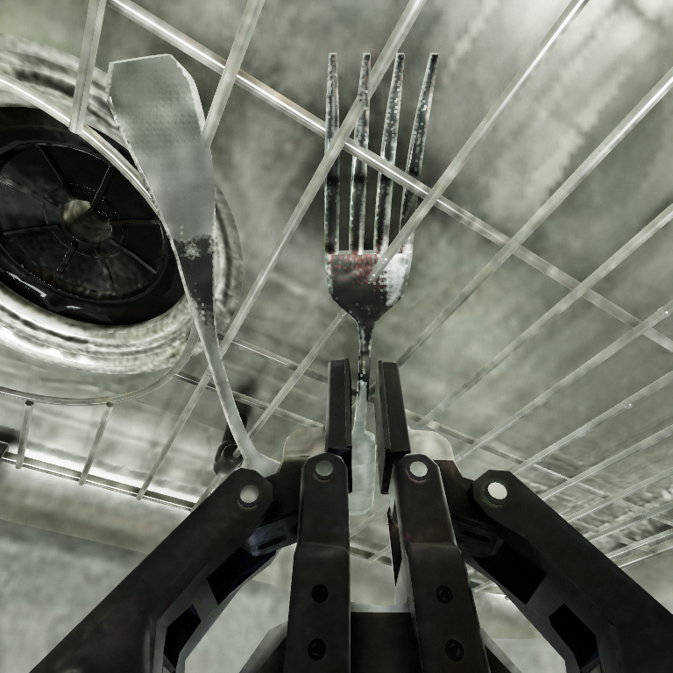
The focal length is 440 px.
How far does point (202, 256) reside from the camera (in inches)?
4.61

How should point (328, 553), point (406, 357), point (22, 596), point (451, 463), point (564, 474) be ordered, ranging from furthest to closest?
point (564, 474) > point (22, 596) > point (406, 357) > point (451, 463) > point (328, 553)

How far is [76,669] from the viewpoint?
7.9 cm

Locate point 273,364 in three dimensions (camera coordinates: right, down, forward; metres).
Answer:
(-0.027, 0.012, 0.190)

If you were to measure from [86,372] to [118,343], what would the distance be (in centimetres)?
2.3

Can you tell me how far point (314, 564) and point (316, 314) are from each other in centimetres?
9.9

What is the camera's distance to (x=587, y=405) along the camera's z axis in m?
0.201

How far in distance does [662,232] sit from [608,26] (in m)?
0.068

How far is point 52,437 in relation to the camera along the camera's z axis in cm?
21.2

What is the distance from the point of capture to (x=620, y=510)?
25.4 centimetres

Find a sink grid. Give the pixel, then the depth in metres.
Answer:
(419, 188), 0.110 metres

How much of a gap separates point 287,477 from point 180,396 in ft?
0.350

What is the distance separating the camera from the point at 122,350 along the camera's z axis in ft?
0.616

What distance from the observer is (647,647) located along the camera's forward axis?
8.1 cm

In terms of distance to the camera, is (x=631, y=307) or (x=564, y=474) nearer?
(x=631, y=307)

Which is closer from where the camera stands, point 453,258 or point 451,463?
point 451,463

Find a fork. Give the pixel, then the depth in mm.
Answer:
(361,261), 123 mm

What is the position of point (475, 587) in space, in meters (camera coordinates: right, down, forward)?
(0.090, 0.162, 0.283)

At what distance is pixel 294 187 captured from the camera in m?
0.139
